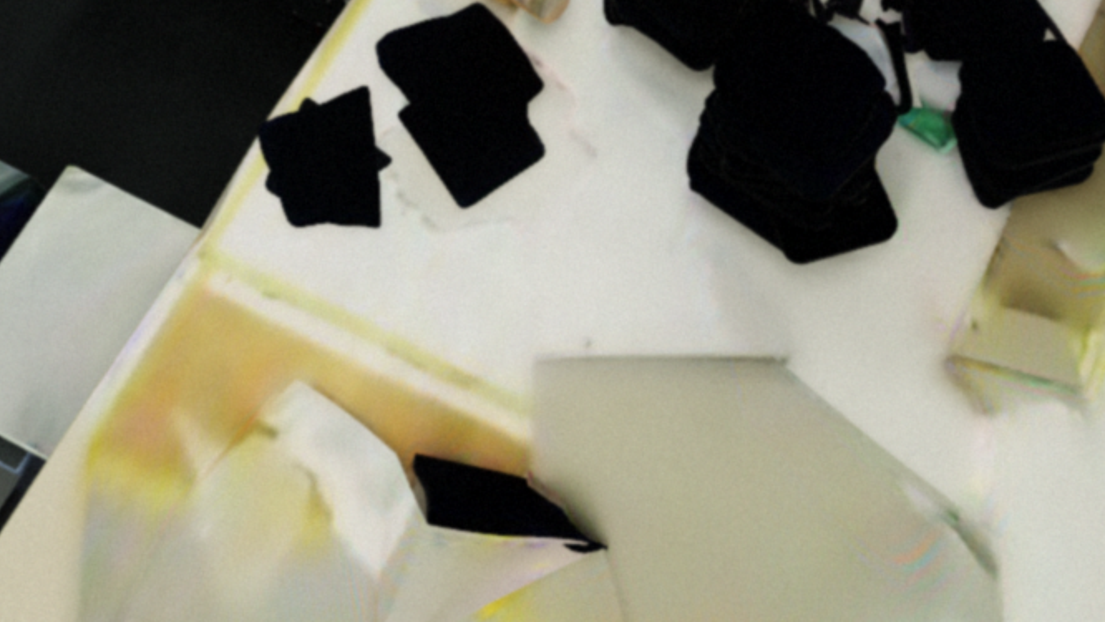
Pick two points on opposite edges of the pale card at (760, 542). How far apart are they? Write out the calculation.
Actual size ≈ 32.3 cm
Edge pixels: (619, 604), (919, 474)
Size in the image = √((919 - 619)² + (604 - 474)²) = 327 px
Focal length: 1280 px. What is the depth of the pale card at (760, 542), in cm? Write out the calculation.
Depth = focal length × actual size / size in the image = 1280 × 32.3 / 327 = 126.4 cm
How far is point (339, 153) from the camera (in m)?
1.34
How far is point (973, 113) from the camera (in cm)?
131.8
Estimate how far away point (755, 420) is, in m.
1.27
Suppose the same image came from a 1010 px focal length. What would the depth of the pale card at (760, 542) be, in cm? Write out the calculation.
Depth = focal length × actual size / size in the image = 1010 × 32.3 / 327 = 99.8 cm
